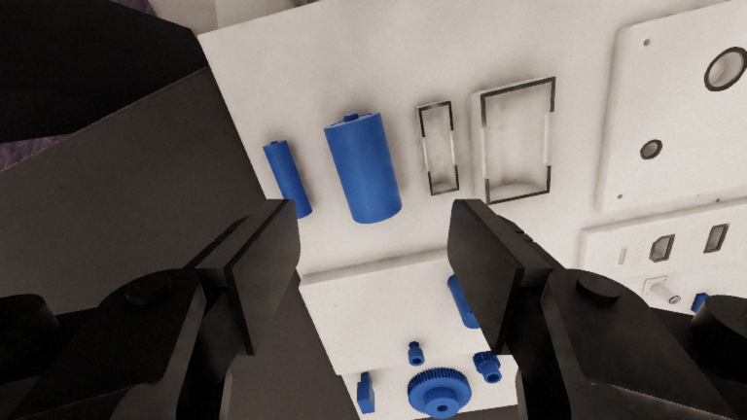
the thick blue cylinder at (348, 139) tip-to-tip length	61 millimetres.
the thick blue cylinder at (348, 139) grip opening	32 millimetres.
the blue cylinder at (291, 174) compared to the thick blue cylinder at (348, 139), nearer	The thick blue cylinder.
